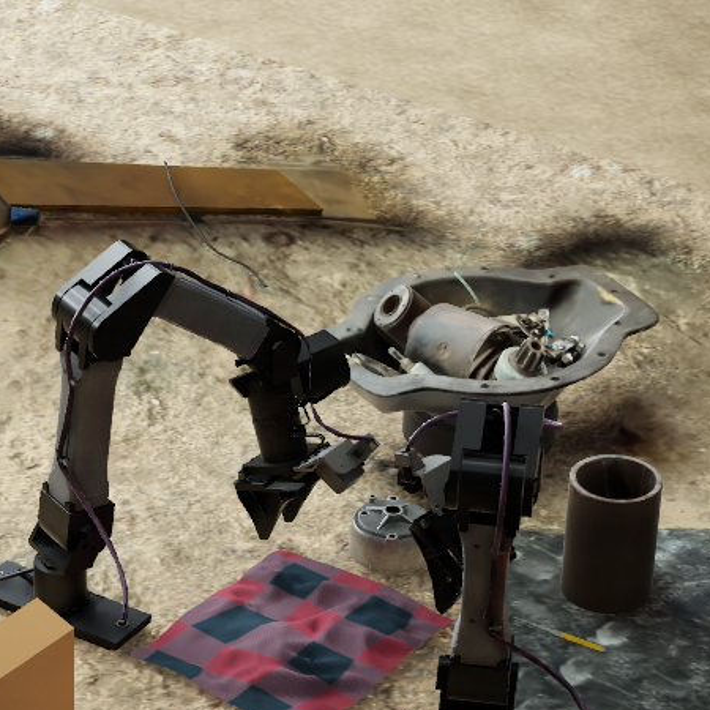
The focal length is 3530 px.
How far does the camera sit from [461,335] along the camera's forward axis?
441.8 cm

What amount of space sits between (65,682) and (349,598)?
0.517 meters

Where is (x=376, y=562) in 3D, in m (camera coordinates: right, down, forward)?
(0.026, 0.250, 4.259)

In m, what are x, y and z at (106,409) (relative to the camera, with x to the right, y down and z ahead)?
(-0.284, 0.062, 4.042)

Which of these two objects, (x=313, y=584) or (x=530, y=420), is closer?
(x=530, y=420)

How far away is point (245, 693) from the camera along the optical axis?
4017 mm

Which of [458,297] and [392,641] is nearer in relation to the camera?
[392,641]

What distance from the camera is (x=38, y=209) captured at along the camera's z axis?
504.3 centimetres

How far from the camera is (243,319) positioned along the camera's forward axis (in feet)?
13.443

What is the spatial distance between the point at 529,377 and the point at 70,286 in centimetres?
66.7

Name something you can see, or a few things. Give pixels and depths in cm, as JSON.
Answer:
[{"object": "brown metal tube", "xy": [612, 530], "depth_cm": 414.7}]

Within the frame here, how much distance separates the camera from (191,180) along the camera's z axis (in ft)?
16.795

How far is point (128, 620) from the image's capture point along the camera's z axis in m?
4.129

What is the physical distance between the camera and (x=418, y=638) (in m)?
4.135

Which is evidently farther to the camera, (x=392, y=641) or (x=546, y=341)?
(x=546, y=341)

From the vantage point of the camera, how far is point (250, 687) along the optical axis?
4.021 m

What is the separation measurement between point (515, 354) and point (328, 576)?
384mm

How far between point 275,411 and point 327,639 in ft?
0.936
